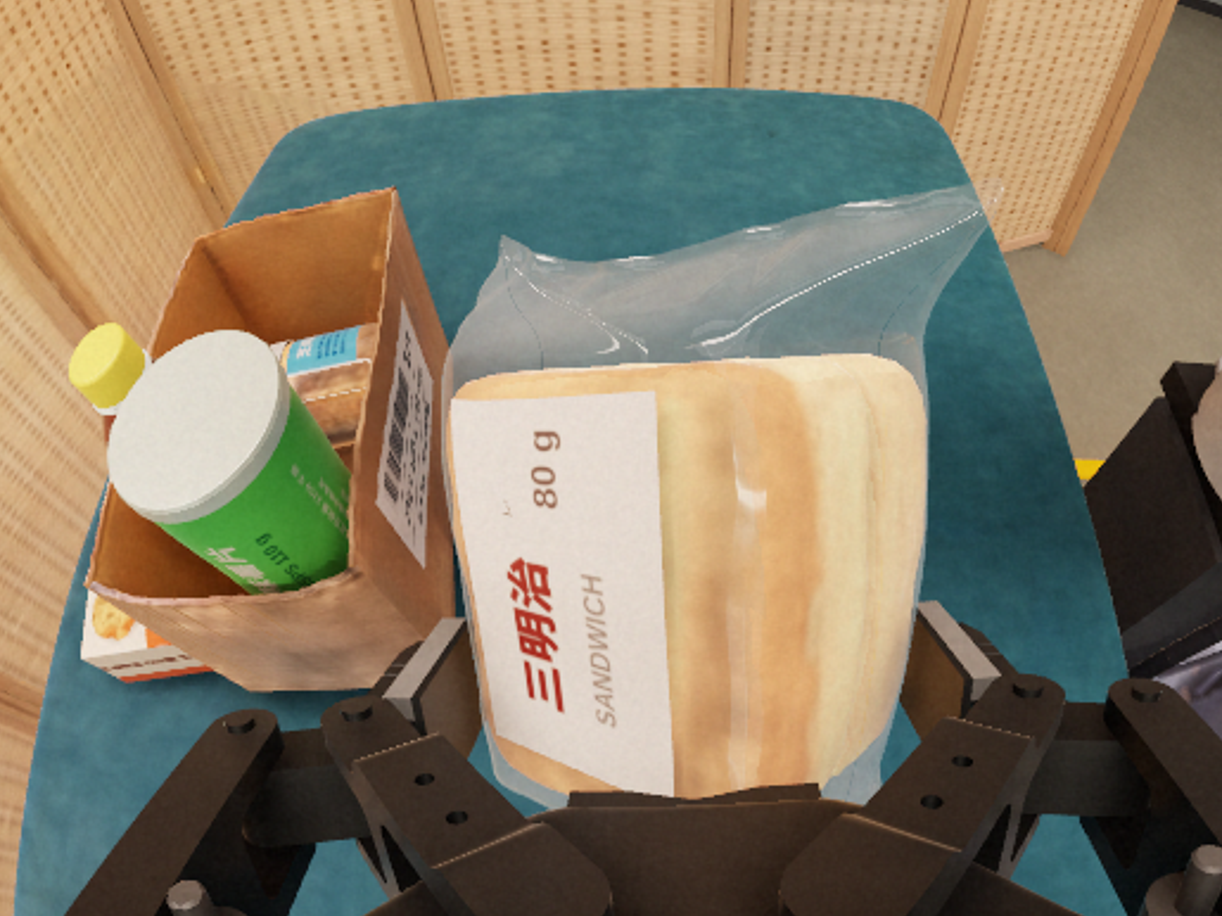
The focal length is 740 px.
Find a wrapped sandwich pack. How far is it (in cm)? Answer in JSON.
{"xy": [651, 618], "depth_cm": 10.6}
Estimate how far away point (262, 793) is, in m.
0.090
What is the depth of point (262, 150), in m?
1.117
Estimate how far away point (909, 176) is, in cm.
60.5
